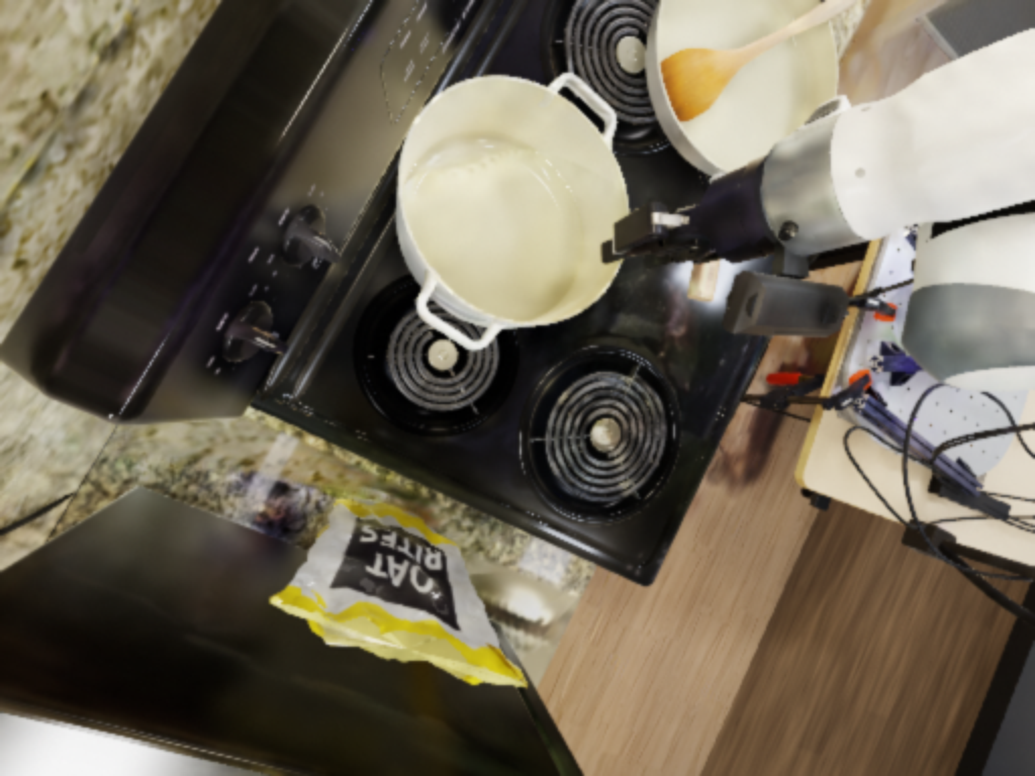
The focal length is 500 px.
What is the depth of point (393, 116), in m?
0.382
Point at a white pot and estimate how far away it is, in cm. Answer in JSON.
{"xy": [494, 243], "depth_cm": 57.5}
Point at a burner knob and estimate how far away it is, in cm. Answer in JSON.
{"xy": [300, 235], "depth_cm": 31.5}
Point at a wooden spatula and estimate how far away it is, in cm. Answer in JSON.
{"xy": [676, 69], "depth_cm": 63.6}
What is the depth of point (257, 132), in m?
0.267
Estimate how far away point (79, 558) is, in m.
0.375
